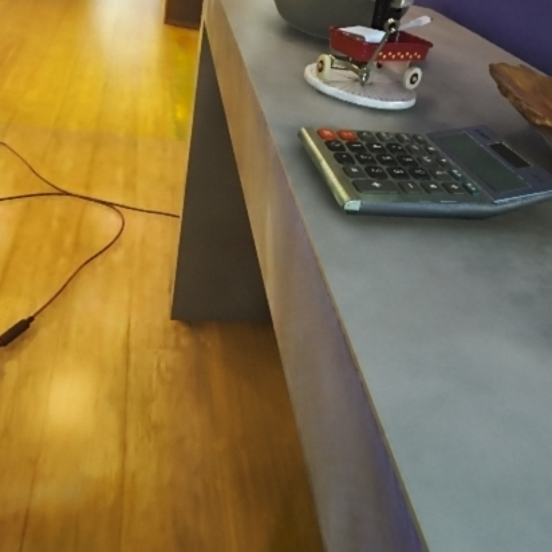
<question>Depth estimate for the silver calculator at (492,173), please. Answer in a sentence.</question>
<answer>The camera sees the silver calculator at (492,173) at a depth of 35.0 cm.</answer>
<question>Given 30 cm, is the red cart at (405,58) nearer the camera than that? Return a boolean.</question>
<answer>False</answer>
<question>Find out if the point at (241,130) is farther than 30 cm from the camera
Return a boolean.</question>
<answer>True</answer>
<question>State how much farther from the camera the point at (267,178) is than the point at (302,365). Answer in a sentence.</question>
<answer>The difference in camera distance, the point at (267,178) minus the point at (302,365), is 10.6 cm.</answer>
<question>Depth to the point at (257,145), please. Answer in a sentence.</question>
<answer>From the look of it, the point at (257,145) is 44.0 cm from the camera.</answer>
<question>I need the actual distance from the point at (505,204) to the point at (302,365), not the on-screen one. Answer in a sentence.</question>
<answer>The vector from the point at (505,204) to the point at (302,365) has a length of 15.1 cm.</answer>
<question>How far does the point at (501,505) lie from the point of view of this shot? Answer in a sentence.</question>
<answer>Relative to the camera, the point at (501,505) sits at a depth of 17.8 cm.</answer>
